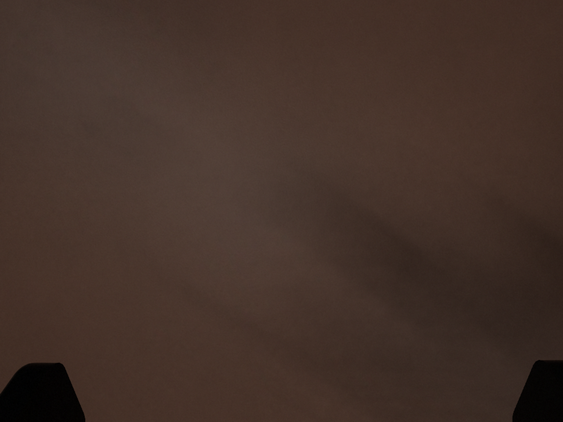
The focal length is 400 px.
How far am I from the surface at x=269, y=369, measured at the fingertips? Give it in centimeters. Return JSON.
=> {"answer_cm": 22.1}
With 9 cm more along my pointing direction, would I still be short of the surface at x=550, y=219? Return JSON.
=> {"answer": true}
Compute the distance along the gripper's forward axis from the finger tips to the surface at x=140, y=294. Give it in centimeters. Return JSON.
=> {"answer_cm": 15.1}
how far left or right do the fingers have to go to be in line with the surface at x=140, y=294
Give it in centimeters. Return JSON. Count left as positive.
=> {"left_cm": 11.1}
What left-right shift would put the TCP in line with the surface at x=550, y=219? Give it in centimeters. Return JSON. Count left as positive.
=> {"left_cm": -17.0}
